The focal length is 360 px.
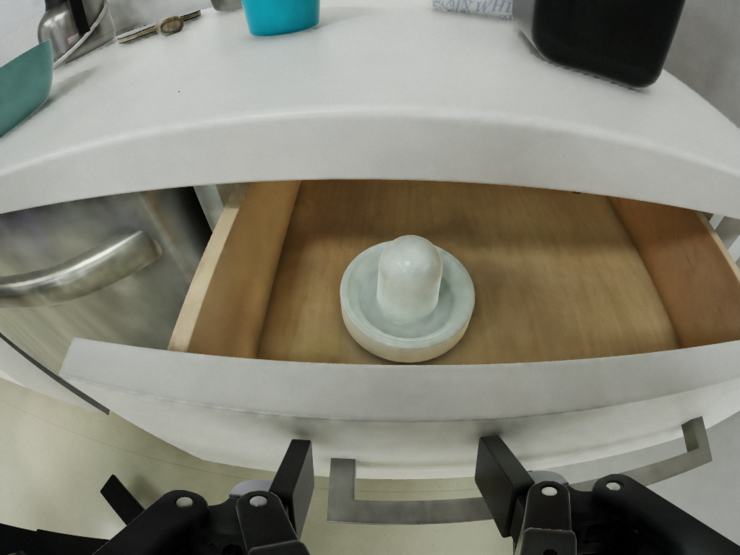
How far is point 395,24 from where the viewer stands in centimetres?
26.1

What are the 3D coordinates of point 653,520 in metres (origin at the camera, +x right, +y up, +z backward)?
(0.066, -0.056, -0.050)

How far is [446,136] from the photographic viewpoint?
5.76 inches

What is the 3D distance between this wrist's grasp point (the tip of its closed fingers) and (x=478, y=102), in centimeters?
15.5

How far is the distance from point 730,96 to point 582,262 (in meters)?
0.251

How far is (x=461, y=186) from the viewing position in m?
0.372

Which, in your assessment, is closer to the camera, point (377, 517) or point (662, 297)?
point (377, 517)

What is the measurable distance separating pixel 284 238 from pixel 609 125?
0.273m

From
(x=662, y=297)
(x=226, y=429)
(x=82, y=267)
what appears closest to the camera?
(x=226, y=429)

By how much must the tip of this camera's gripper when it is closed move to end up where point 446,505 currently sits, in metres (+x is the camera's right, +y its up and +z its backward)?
(0.026, -0.036, -0.013)

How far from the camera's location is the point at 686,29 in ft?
0.712

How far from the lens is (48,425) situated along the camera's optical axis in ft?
2.634

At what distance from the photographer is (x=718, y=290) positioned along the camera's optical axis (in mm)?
192

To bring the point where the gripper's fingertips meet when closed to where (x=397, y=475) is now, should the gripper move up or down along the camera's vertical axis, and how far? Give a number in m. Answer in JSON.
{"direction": "down", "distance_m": 0.058}

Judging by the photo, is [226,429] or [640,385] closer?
[640,385]

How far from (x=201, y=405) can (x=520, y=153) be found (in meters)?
0.166

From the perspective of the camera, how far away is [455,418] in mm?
99

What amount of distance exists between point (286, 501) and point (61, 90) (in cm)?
47.3

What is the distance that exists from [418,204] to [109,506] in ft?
3.695

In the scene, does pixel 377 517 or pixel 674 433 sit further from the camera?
pixel 674 433

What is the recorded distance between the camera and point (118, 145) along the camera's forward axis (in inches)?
5.76

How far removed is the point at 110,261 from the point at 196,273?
0.286 feet

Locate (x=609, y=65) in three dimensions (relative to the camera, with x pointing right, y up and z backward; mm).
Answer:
(163, 145, -175)

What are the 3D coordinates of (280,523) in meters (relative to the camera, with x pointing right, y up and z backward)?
(-0.021, -0.057, -0.067)

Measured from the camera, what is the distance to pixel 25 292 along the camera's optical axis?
7.22 inches

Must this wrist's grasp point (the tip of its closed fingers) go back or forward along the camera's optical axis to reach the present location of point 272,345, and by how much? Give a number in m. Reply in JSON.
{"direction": "forward", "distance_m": 0.128}

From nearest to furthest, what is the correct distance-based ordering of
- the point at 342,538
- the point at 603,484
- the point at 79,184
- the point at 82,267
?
the point at 603,484
the point at 79,184
the point at 82,267
the point at 342,538
